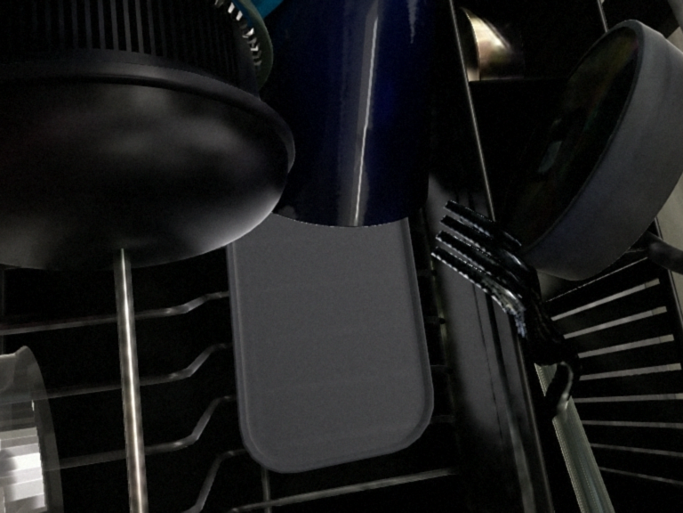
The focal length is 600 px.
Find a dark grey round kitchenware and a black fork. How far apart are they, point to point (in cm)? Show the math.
Dark grey round kitchenware: pixel (583, 190), depth ≈ 15.6 cm
Black fork: pixel (532, 330), depth ≈ 18.6 cm
Gap in the image plane ≈ 4.1 cm
Depth gap = 18.6 - 15.6 = 3.0 cm
Distance = √(gap in the image plane² + depth gap²) = √(4.1² + 3.0²) = 5.1 cm
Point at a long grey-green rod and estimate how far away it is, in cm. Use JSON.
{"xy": [587, 487], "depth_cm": 19.8}
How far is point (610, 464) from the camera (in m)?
0.26
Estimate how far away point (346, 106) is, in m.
0.20
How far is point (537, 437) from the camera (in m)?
0.18
